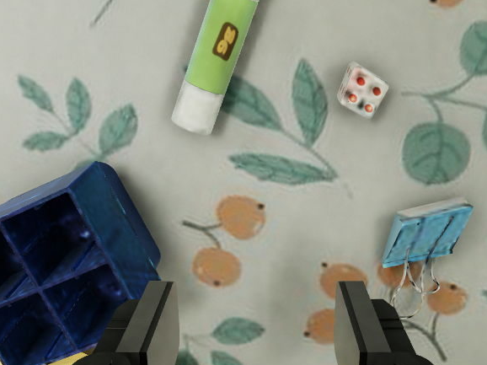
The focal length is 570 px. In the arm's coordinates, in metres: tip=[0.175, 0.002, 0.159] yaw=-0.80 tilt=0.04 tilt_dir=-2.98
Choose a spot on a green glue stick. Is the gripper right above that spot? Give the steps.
Green glue stick: at (231, 31)
Spot straight below the gripper: (266, 184)
Offset right in the image ≈ -0.013 m
Offset up in the image ≈ 0.067 m
Image right, in the arm's axes = (cos(yaw), sin(yaw)) = (cos(-0.80), sin(-0.80)) = (0.697, -0.717)
Image up, in the arm's axes = (-sin(yaw), cos(yaw)) = (0.717, 0.697)
Move = offset right × image right + offset up × image up = -0.013 × (0.697, -0.717) + 0.067 × (0.717, 0.697) = (0.039, 0.056) m
New position = tip + move = (0.175, 0.002) + (0.039, 0.056) = (0.214, 0.058) m
Length of the move = √(0.039² + 0.056²) = 0.068 m
Lined up (within 0.02 m)? 0.068 ≥ 0.02, so no
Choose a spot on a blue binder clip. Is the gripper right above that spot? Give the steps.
Blue binder clip: at (404, 244)
Spot straight below the gripper: (266, 184)
Offset right in the image ≈ 0.063 m
Offset up in the image ≈ -0.025 m
Image right, in the arm's axes = (cos(yaw), sin(yaw)) = (cos(-0.80), sin(-0.80)) = (0.697, -0.717)
Image up, in the arm's axes = (-sin(yaw), cos(yaw)) = (0.717, 0.697)
Move = offset right × image right + offset up × image up = 0.063 × (0.697, -0.717) + (-0.025) × (0.717, 0.697) = (0.026, -0.063) m
New position = tip + move = (0.175, 0.002) + (0.026, -0.063) = (0.201, -0.061) m
Length of the move = √(0.026² + (-0.063)²) = 0.068 m
Lined up (within 0.02 m)? 0.068 ≥ 0.02, so no
